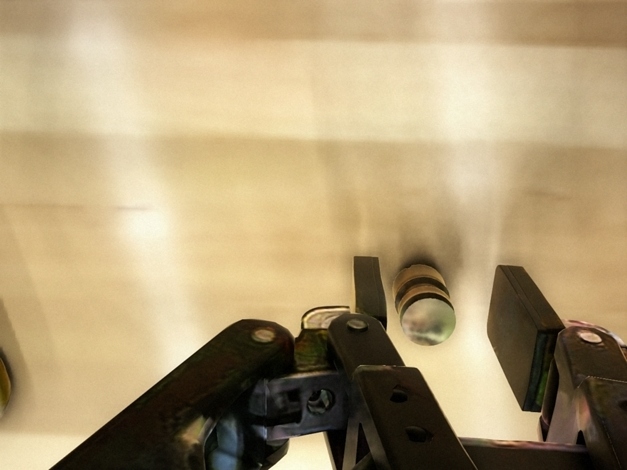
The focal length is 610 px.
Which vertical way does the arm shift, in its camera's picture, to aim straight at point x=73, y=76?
Up.
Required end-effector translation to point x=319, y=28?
3 centimetres left, 7 centimetres up and 1 centimetre forward.
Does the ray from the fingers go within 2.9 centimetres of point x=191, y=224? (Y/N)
N.
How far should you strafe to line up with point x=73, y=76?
10 centimetres left.
